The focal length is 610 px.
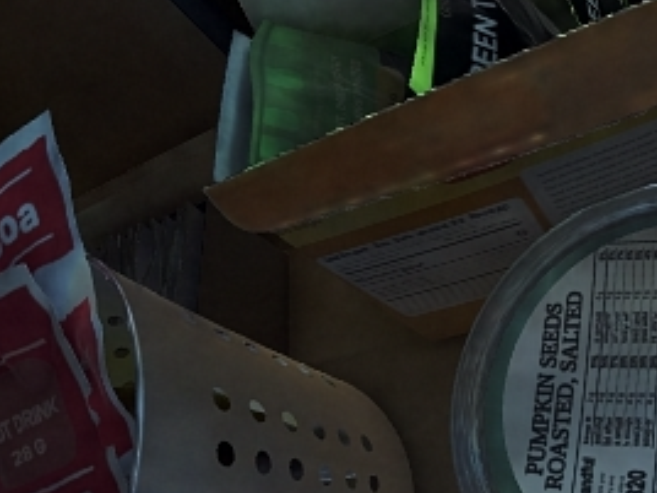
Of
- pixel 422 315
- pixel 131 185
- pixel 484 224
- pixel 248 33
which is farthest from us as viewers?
pixel 131 185

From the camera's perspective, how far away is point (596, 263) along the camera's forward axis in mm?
154

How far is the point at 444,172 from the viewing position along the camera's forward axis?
0.141 meters

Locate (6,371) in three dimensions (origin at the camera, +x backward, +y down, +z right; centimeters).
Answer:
(-17.3, 4.0, -10.2)

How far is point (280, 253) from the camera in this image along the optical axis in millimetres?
310

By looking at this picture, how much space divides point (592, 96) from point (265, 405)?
0.394 feet

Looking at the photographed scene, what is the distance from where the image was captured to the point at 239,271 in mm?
276

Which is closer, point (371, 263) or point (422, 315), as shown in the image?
point (371, 263)

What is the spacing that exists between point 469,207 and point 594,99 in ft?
0.153

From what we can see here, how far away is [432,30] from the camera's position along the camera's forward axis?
0.142 m

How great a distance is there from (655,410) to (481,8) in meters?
0.115

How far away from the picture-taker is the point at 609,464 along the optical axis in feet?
0.428

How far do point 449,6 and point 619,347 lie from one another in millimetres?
100

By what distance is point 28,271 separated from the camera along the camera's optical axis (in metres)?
0.172

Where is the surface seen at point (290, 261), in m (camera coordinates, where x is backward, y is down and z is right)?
(-0.314, 0.008, -0.020)

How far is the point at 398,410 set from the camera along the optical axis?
24.6 cm

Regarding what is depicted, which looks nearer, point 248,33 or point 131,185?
point 248,33

